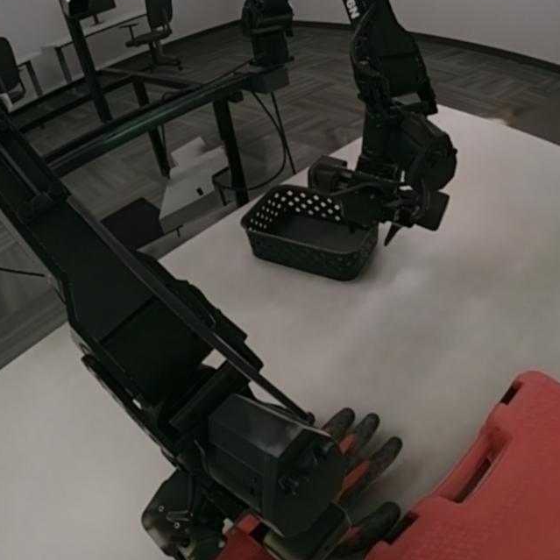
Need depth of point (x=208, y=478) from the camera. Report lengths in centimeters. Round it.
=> 28 cm.
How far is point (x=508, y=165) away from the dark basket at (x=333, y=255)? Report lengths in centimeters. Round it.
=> 52 cm.
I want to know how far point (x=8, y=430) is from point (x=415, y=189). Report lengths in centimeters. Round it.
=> 60 cm.
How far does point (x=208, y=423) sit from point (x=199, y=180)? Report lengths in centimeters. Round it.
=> 72 cm.
